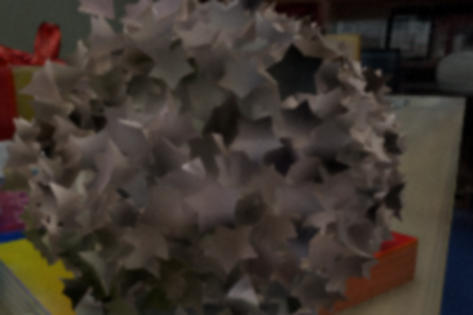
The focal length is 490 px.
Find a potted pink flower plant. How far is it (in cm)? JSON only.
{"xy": [184, 168], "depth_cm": 10.8}
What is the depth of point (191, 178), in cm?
11.3
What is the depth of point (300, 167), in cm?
12.0
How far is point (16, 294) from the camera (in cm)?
27.2
